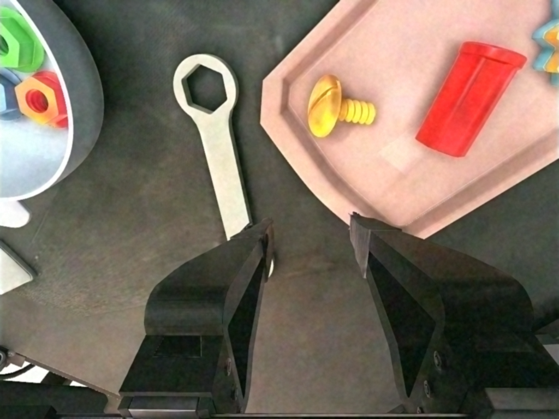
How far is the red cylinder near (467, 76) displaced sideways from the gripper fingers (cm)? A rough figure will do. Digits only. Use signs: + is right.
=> 7
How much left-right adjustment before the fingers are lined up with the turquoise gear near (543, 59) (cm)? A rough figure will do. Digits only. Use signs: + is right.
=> 12
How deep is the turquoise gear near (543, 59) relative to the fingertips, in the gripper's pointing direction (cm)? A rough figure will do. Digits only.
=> 6
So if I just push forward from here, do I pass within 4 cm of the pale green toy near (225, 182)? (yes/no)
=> No
